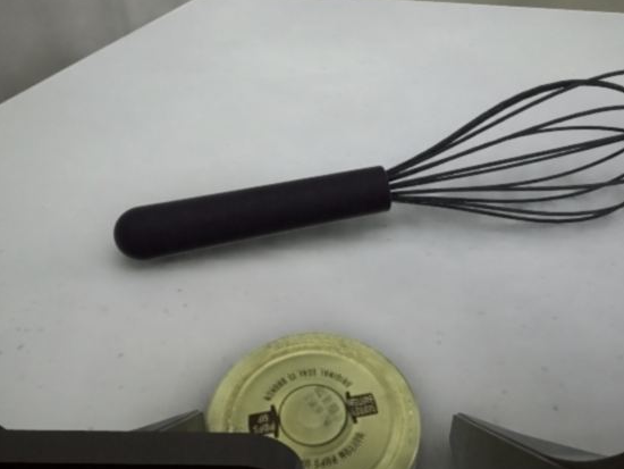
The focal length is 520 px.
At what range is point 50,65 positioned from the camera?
670 millimetres

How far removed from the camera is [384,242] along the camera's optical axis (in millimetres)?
242

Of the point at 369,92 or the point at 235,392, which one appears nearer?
the point at 235,392

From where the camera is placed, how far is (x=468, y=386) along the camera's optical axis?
0.587 feet

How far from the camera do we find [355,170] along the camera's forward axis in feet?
0.760

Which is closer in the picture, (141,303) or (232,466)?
(232,466)

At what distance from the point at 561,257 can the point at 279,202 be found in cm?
12.7

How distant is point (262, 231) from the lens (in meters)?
0.227

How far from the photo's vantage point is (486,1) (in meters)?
0.900

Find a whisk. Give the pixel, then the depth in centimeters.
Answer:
[325, 206], 22.5 centimeters

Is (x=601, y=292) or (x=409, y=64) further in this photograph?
(x=409, y=64)

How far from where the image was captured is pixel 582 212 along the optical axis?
234 mm

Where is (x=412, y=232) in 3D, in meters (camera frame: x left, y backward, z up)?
(-0.048, -0.247, 0.001)

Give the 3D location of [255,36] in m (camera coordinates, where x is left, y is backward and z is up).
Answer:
(0.051, -0.481, 0.182)

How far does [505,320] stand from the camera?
20.2cm

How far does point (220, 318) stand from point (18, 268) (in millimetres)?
99

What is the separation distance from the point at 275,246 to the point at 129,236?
0.206 feet

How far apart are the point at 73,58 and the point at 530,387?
717 millimetres
